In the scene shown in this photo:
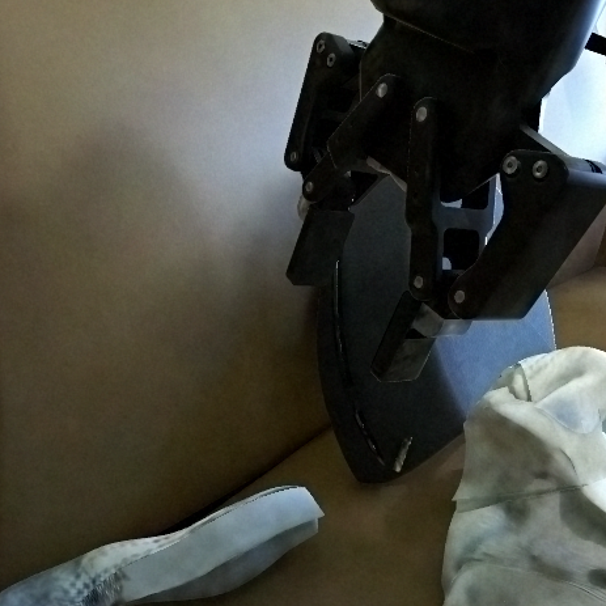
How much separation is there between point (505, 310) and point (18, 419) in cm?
28.5

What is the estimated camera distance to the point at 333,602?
1.335 ft

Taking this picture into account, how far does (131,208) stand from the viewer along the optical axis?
16.25 inches

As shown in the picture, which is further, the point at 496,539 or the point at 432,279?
the point at 496,539

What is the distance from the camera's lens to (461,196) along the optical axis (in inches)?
9.93

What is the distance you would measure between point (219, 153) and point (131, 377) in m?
0.16

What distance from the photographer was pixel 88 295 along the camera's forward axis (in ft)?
1.31

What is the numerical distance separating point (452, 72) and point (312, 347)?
1.212ft

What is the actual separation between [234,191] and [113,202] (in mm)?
97

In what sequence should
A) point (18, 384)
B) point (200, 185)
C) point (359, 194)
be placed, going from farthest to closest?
point (200, 185), point (18, 384), point (359, 194)

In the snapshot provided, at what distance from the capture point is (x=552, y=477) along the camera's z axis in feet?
1.21

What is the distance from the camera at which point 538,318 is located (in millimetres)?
623

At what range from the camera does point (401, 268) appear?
0.49 meters

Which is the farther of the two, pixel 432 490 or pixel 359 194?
pixel 432 490

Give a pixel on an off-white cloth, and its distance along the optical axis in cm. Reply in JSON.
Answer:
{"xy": [555, 515], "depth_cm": 37.2}

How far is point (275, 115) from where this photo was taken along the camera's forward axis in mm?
513

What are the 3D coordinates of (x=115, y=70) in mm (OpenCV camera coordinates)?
(-111, -138, 407)

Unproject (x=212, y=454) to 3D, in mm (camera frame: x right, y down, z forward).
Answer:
(-68, 114, 524)
